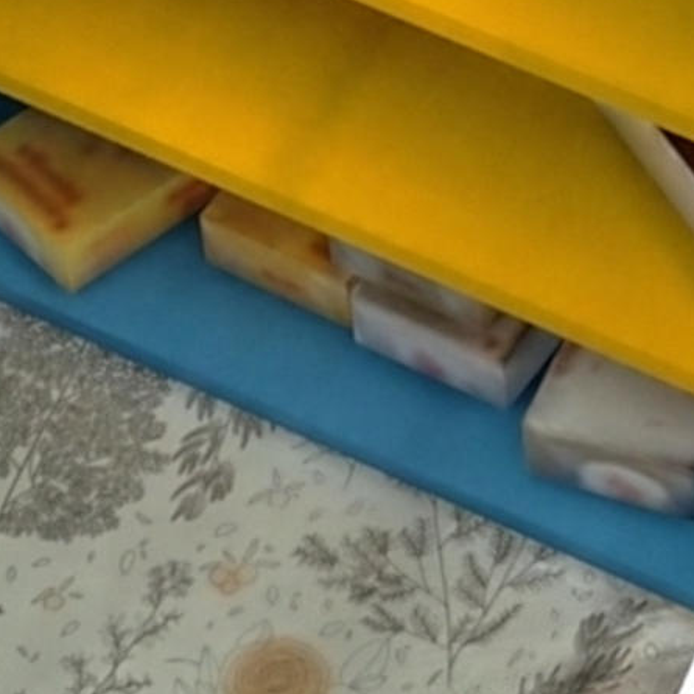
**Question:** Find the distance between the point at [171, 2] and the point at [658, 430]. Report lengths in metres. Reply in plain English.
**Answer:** Looks like 0.24 metres.

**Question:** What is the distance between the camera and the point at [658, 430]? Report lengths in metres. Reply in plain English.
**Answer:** About 2.12 metres from the camera.

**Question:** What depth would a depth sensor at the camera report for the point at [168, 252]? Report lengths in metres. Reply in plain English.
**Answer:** Estimated at 2.23 metres.

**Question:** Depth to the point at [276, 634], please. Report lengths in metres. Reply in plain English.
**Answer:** It's about 2.12 metres away.

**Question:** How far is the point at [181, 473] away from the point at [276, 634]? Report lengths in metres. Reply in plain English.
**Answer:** Somewhere around 0.09 metres.

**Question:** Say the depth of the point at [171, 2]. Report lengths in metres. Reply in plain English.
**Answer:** Close to 2.13 metres.

